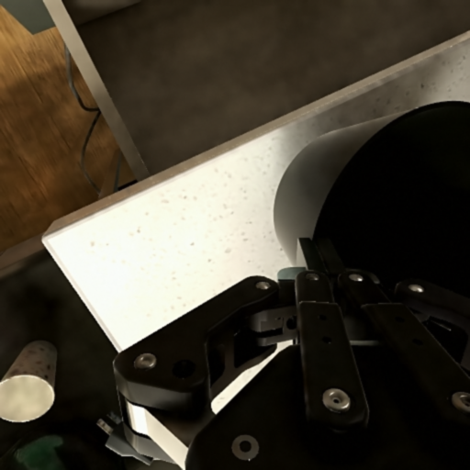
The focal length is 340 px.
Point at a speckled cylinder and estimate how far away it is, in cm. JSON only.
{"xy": [27, 374], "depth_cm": 52.9}
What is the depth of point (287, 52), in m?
0.388
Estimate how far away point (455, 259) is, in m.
0.228
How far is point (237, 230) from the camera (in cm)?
26.8
